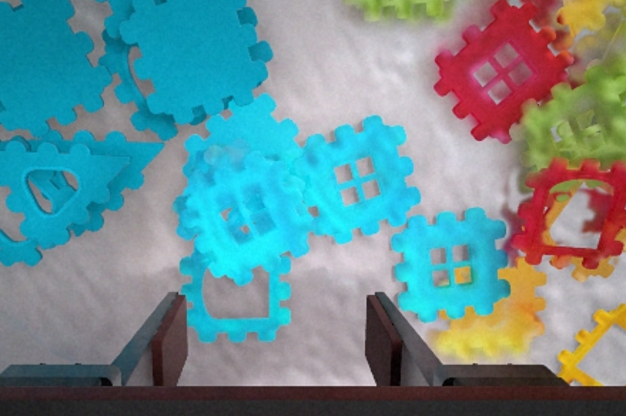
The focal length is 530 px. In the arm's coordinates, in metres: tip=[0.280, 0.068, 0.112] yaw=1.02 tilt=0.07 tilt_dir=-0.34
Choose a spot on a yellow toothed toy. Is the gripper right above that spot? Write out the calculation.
Yellow toothed toy: at (586, 6)
Going straight down, the gripper lands at: (273, 263)
Gap right in the image ≈ 0.138 m
Gap up in the image ≈ 0.116 m
Image right, in the arm's axes = (cos(yaw), sin(yaw)) = (cos(1.02), sin(1.02)) = (0.523, 0.852)
Image up, in the arm's axes = (-sin(yaw), cos(yaw)) = (-0.852, 0.523)
Move = gap right · image right + gap up · image up = 0.138 · (0.523, 0.852) + 0.116 · (-0.852, 0.523) = (-0.027, 0.178) m
New position = tip + move = (0.280, 0.068) + (-0.027, 0.178) = (0.253, 0.246) m
Distance to move = √((-0.027)² + 0.178²) = 0.180 m
Lined up (within 0.02 m)? 0.180 ≥ 0.02, so no
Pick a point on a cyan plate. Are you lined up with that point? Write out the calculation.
Cyan plate: at (43, 42)
Going straight down, the gripper lands at: (273, 263)
Gap right in the image ≈ -0.098 m
Gap up in the image ≈ 0.103 m
Image right, in the arm's axes = (cos(yaw), sin(yaw)) = (cos(1.02), sin(1.02)) = (0.523, 0.852)
Image up, in the arm's axes = (-sin(yaw), cos(yaw)) = (-0.852, 0.523)
Move = gap right · image right + gap up · image up = -0.098 · (0.523, 0.852) + 0.103 · (-0.852, 0.523) = (-0.139, -0.030) m
New position = tip + move = (0.280, 0.068) + (-0.139, -0.030) = (0.141, 0.038) m
Distance to move = √((-0.139)² + (-0.030)²) = 0.142 m
Lined up (within 0.02 m)? 0.142 ≥ 0.02, so no
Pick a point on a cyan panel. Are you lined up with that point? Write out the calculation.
Cyan panel: at (220, 160)
Going straight down, the gripper lands at: (273, 263)
Gap right in the image ≈ -0.025 m
Gap up in the image ≈ 0.050 m
Image right, in the arm's axes = (cos(yaw), sin(yaw)) = (cos(1.02), sin(1.02)) = (0.523, 0.852)
Image up, in the arm's axes = (-sin(yaw), cos(yaw)) = (-0.852, 0.523)
Move = gap right · image right + gap up · image up = -0.025 · (0.523, 0.852) + 0.050 · (-0.852, 0.523) = (-0.056, 0.005) m
New position = tip + move = (0.280, 0.068) + (-0.056, 0.005) = (0.224, 0.073) m
Distance to move = √((-0.056)² + 0.005²) = 0.056 m
Lined up (within 0.02 m)? 0.056 ≥ 0.02, so no
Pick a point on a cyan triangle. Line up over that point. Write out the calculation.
Cyan triangle: at (99, 175)
Going straight down, the gripper lands at: (273, 263)
Gap right in the image ≈ -0.080 m
Gap up in the image ≈ 0.044 m
Image right, in the arm's axes = (cos(yaw), sin(yaw)) = (cos(1.02), sin(1.02)) = (0.523, 0.852)
Image up, in the arm's axes = (-sin(yaw), cos(yaw)) = (-0.852, 0.523)
Move = gap right · image right + gap up · image up = -0.080 · (0.523, 0.852) + 0.044 · (-0.852, 0.523) = (-0.079, -0.045) m
New position = tip + move = (0.280, 0.068) + (-0.079, -0.045) = (0.201, 0.023) m
Distance to move = √((-0.079)² + (-0.045)²) = 0.091 m
Lined up to begin with (within 0.02 m)? 0.091 ≥ 0.02, so no
